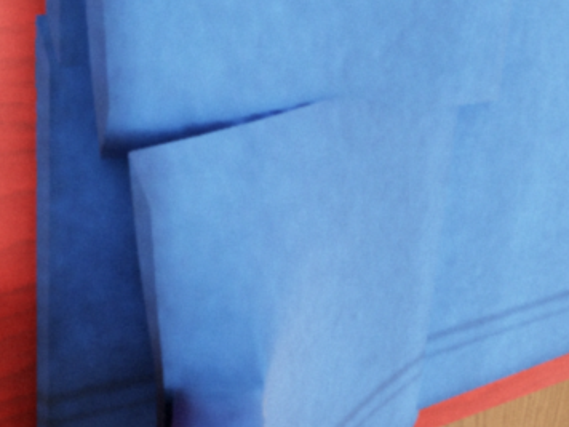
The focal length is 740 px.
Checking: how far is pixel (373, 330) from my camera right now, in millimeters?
~132 mm
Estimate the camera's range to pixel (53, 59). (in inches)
~3.8 in
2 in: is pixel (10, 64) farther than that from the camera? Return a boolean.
True
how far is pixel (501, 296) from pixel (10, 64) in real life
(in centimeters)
~11.2 cm
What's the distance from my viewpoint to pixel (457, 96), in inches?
~5.1 in
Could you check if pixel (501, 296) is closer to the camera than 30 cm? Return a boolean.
True
